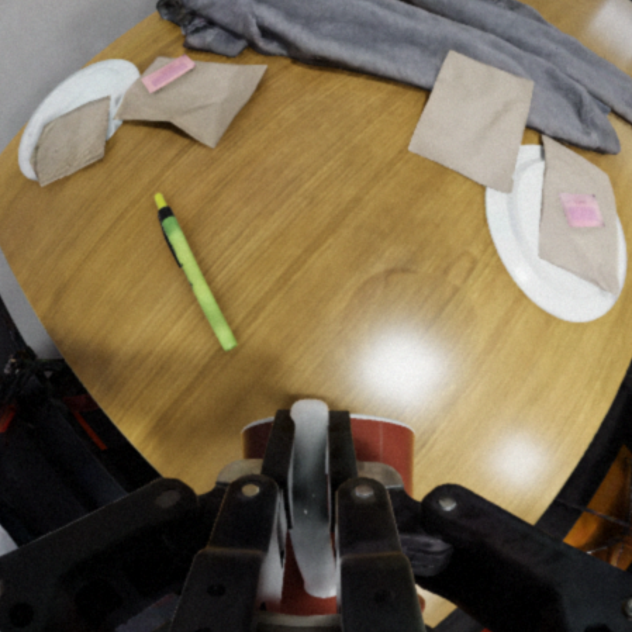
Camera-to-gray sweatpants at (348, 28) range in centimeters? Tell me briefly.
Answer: About 27.6 cm from the camera.
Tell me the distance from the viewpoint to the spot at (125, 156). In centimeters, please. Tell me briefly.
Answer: Estimated at 28.6 cm.
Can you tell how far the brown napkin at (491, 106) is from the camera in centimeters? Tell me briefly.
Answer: Around 27.5 cm.
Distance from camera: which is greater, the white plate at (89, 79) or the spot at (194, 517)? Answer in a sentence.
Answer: The white plate at (89, 79) is the more distant one.
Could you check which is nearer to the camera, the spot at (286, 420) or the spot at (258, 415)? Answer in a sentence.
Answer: The spot at (286, 420) is in front.
